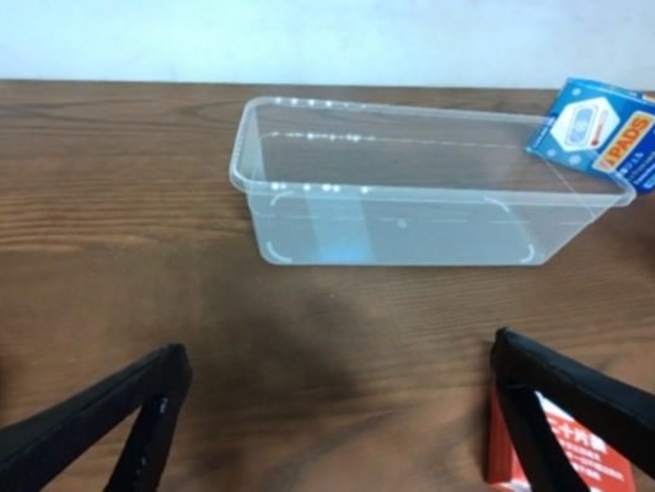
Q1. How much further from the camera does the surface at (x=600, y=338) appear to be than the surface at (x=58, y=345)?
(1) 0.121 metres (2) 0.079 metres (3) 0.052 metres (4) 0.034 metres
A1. 4

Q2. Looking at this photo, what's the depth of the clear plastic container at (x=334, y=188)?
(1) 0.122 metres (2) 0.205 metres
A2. 2

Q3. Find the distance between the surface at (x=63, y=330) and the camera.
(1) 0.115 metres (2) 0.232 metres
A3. 2

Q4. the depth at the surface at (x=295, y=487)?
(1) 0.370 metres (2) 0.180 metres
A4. 2

